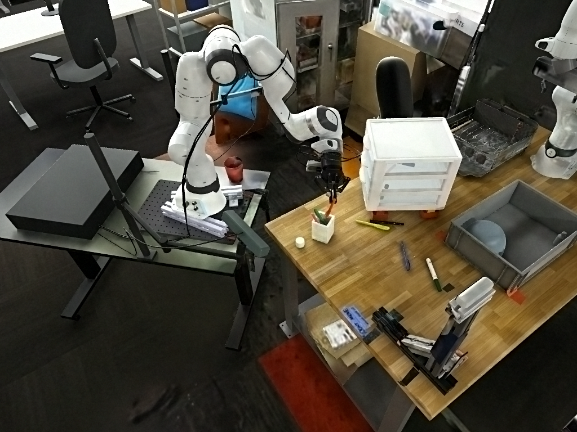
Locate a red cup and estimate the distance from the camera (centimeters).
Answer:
(232, 169), 171.2 centimeters

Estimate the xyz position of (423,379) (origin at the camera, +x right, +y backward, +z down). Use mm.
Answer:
(398, -1152, 485)

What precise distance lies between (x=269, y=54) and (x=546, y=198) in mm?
1167

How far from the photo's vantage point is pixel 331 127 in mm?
1356

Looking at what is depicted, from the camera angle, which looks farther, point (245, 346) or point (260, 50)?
point (245, 346)

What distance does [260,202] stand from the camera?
5.583ft

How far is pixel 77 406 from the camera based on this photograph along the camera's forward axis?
1865 mm

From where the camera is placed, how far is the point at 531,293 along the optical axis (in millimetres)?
1337

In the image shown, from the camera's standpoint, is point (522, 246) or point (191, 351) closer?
point (522, 246)

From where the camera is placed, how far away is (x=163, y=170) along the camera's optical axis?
187.1 centimetres

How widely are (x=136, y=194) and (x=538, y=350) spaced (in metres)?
2.110

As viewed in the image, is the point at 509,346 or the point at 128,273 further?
the point at 128,273

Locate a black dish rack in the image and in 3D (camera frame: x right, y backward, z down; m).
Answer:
(495, 142), at (0.999, -1.887, -0.358)

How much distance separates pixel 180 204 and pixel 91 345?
42.68 inches

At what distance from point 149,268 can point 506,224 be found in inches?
77.28

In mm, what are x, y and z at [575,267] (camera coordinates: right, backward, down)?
(1034, -1405, 186)

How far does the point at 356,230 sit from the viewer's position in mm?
1567

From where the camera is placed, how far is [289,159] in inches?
123.09

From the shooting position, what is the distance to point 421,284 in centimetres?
137.9
